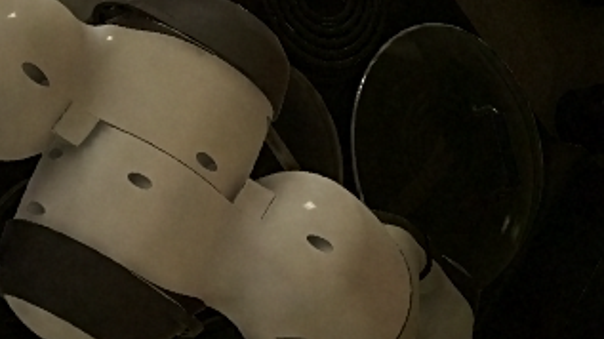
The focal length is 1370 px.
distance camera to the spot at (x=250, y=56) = 76 centimetres
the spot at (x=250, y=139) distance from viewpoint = 76 centimetres
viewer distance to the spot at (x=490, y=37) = 174 centimetres
